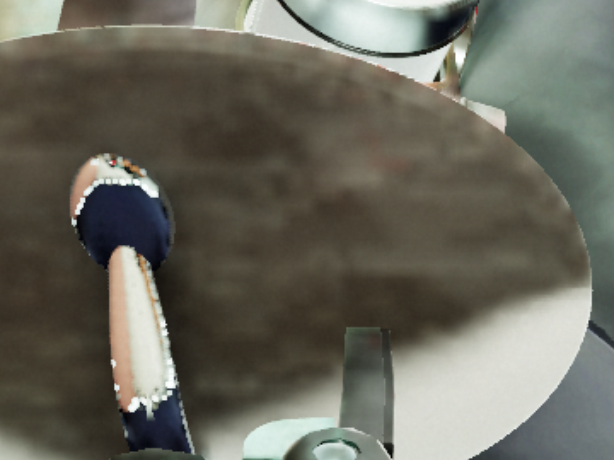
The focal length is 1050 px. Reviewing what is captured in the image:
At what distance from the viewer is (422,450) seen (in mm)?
273

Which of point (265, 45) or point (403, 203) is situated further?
point (403, 203)

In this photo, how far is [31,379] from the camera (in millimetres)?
233

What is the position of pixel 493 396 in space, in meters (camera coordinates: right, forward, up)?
(0.045, 0.254, -0.040)

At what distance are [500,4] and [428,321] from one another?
0.980 ft

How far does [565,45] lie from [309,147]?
339 mm

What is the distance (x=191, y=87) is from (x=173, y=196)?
0.079ft

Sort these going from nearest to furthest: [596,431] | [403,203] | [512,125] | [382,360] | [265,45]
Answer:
[382,360] < [265,45] < [403,203] < [596,431] < [512,125]

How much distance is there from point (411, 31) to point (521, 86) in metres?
0.318

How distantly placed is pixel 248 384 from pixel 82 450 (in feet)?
0.174

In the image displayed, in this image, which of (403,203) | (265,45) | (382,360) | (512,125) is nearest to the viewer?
(382,360)

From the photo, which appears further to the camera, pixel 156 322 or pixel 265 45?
pixel 156 322

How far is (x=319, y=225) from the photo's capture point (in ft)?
0.653

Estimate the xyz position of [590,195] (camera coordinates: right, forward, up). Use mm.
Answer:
(133, 491, 16)

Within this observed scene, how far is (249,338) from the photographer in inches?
8.73

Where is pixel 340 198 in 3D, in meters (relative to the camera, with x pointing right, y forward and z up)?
(0.006, 0.195, 0.006)

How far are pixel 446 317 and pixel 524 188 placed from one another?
0.124 ft

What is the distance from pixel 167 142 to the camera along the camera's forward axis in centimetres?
18.4

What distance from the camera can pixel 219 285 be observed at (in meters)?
0.209

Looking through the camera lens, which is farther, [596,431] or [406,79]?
[596,431]

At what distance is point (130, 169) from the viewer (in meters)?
0.185

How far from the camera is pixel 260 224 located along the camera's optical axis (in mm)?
198

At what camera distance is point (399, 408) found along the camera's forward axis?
0.822 feet
